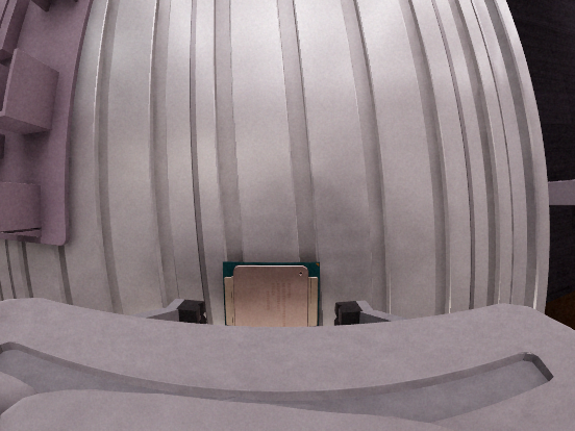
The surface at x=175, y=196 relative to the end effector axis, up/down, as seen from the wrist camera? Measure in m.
0.058 metres up
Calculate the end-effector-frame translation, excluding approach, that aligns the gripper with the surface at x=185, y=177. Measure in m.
0.047 metres left; 0.069 metres up
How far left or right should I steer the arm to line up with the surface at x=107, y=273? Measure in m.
0.105 metres left
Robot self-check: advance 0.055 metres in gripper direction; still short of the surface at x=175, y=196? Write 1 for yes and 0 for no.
0
